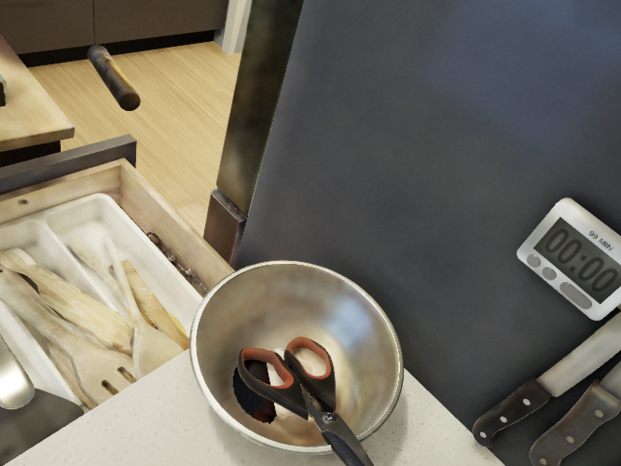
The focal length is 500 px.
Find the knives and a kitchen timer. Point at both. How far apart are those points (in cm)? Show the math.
Knives: pixel (590, 360), depth ≈ 40.1 cm
Kitchen timer: pixel (595, 280), depth ≈ 35.8 cm
Gap across the image ≈ 7.0 cm
Depth gap = 40.1 - 35.8 = 4.3 cm
Distance = √(gap across the image² + depth gap²) = √(7.0² + 4.3²) = 8.2 cm
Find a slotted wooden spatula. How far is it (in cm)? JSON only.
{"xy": [97, 366], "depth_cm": 54.9}
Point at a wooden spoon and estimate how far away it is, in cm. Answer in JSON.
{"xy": [152, 357], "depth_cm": 56.3}
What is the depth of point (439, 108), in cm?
41.4
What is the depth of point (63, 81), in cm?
214.0
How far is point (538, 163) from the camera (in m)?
0.378
